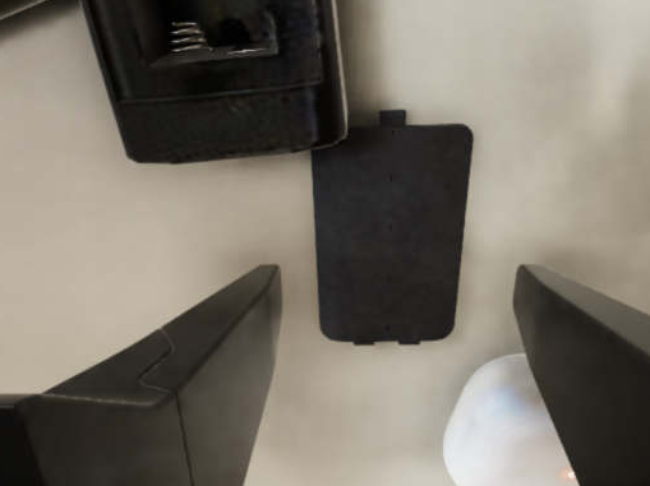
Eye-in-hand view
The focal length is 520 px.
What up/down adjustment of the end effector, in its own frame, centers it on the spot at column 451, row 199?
Up: 0.015 m
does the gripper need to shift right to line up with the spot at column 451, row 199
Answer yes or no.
Yes
